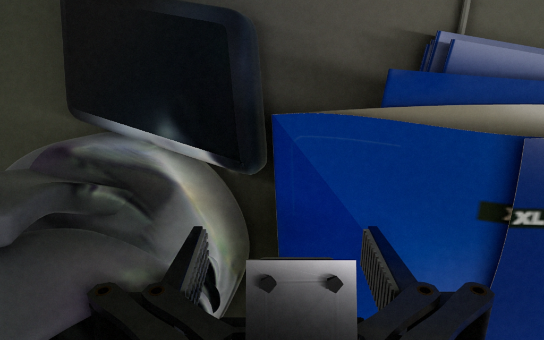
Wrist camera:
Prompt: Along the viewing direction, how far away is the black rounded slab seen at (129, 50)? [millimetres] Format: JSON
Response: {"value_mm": 293}

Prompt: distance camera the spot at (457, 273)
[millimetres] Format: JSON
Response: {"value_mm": 233}

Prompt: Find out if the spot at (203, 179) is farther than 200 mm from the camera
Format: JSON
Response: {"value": true}

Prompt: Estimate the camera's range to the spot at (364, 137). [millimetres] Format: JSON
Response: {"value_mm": 227}

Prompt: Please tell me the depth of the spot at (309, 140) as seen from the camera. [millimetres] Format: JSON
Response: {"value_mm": 241}

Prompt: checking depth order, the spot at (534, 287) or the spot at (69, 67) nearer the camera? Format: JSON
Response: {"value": "spot at (534, 287)"}

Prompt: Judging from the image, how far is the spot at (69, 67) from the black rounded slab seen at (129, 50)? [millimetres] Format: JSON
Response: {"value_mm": 57}

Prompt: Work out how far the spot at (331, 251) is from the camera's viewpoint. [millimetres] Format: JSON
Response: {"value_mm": 260}

